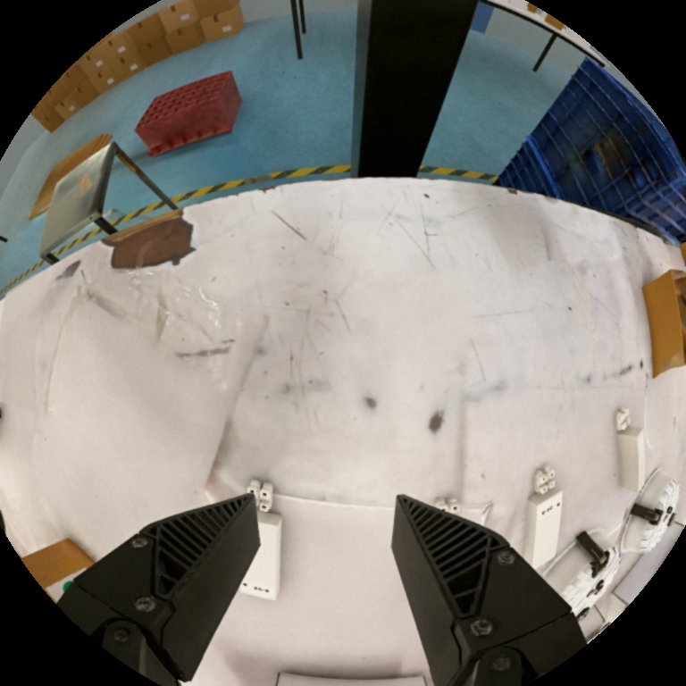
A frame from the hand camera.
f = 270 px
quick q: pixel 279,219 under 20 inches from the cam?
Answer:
Yes
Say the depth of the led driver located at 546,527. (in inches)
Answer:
Close to 6 inches.
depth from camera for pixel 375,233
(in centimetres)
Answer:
I'd say 21 centimetres.
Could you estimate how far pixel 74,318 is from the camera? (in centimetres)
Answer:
20 centimetres.
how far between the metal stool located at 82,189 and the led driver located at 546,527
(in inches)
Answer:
Roughly 43 inches.
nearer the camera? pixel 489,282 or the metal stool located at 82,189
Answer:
Looks like pixel 489,282.
